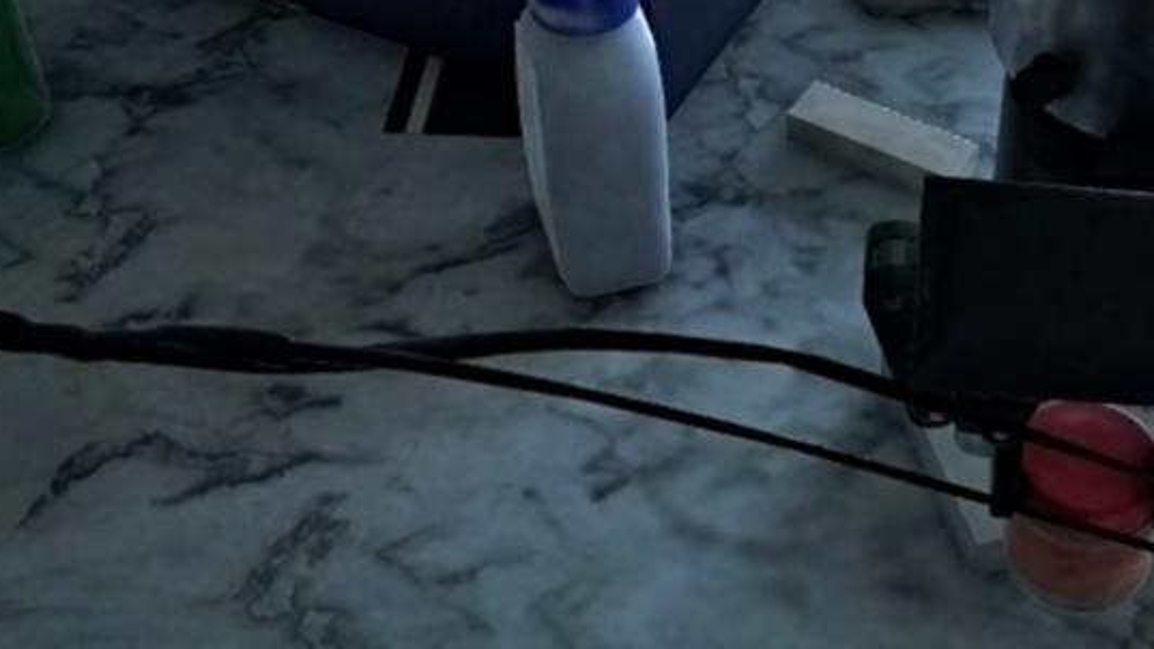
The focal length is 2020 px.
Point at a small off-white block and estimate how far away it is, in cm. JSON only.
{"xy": [858, 132], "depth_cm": 81.4}
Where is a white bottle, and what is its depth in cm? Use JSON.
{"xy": [607, 226], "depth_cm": 73.9}
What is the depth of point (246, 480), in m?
0.711
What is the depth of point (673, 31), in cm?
81.7
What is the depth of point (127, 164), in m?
0.827
